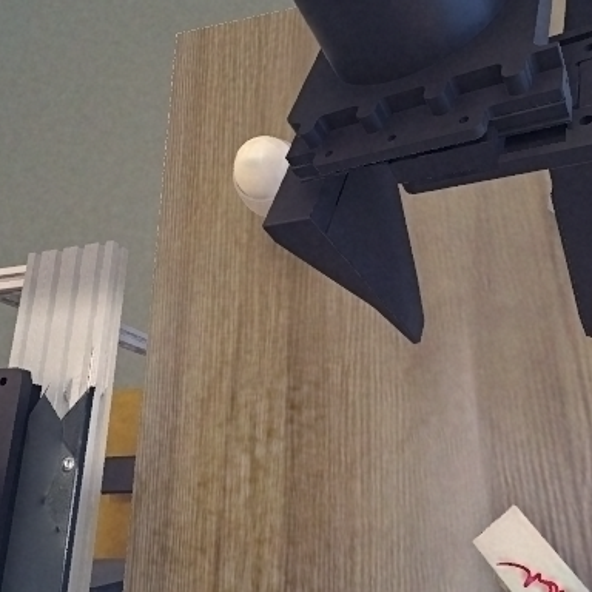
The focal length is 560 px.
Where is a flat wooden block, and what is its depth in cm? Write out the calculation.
Location: (537, 566)
Edge pixels: (506, 585), (551, 547)
Size in the image = sqrt((551 - 506)**2 + (585 - 547)**2) = 59 px
Actual size ~ 2.8 cm
Distance from the camera = focal length * actual size / size in the image = 560 * 2.8 / 59 = 26.6 cm
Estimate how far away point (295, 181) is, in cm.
19.4
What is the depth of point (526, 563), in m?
0.268
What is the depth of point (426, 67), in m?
0.150
